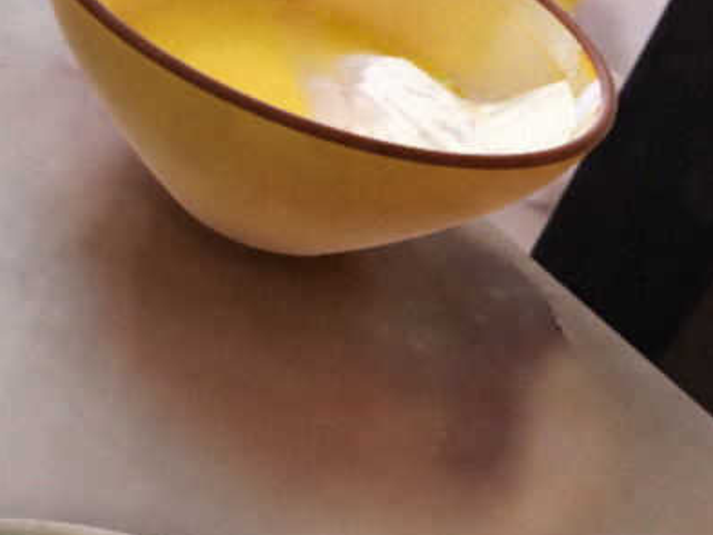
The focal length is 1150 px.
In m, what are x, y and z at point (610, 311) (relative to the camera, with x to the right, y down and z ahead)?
(0.158, 0.026, 0.734)

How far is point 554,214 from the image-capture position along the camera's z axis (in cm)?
78.8

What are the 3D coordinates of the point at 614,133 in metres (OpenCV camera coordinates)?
(0.163, -0.086, 0.736)

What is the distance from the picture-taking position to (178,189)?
0.343m

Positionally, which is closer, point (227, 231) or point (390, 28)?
point (227, 231)

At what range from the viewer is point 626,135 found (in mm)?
726

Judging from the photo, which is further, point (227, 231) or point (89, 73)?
point (227, 231)

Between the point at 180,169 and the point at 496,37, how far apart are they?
0.153 meters

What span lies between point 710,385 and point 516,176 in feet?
1.590

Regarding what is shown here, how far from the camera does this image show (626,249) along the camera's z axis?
722 millimetres

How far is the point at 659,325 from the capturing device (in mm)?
700

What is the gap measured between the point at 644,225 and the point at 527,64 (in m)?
0.324

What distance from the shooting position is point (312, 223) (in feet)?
1.061

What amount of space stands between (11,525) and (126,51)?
4.67 inches

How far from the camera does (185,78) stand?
28.2 centimetres

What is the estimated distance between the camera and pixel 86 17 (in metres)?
0.295
